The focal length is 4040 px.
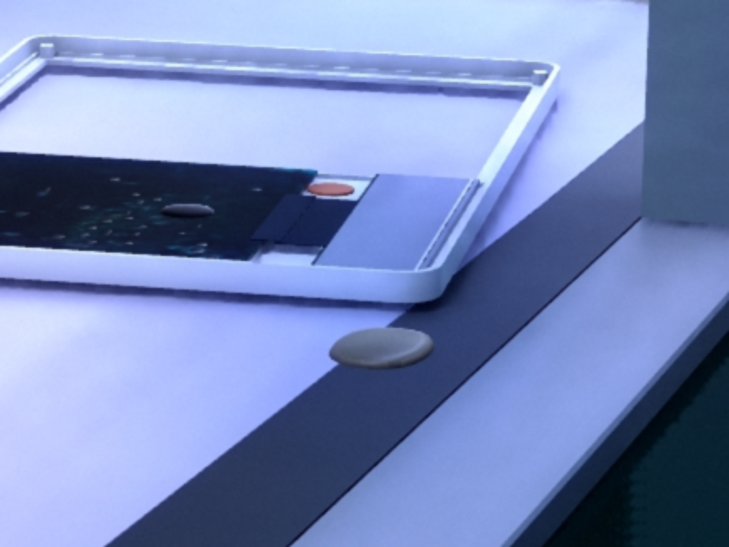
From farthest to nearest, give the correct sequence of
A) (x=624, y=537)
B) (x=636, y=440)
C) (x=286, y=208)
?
(x=286, y=208) > (x=636, y=440) > (x=624, y=537)

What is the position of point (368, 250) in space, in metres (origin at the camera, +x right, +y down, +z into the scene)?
(0.001, -0.006, 1.039)

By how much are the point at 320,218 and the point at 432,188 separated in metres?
0.048

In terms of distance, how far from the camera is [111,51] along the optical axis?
1279 millimetres

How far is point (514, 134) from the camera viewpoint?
3.792ft

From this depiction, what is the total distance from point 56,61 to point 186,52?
0.041 meters

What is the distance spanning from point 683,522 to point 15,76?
1.401 ft

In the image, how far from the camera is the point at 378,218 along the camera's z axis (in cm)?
107.2

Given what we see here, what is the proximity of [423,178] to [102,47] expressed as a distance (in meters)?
0.194

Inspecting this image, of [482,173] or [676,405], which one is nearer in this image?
[676,405]

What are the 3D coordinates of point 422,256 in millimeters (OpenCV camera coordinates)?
(15, -4, 1034)

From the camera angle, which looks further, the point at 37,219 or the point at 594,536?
the point at 37,219

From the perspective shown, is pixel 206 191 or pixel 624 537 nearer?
pixel 624 537

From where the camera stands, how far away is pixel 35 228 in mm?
1052

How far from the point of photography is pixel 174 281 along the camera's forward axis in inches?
39.87

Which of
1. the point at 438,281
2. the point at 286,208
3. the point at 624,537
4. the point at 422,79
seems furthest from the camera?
the point at 422,79

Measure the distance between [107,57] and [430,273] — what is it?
29.6cm

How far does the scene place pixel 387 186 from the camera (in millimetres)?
1107

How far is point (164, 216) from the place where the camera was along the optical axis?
1067 millimetres

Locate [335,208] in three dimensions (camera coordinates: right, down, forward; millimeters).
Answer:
(-8, -17, 1081)

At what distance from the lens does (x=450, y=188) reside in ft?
3.633

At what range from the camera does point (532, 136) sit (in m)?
1.186

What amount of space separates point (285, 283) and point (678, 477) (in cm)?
14.0
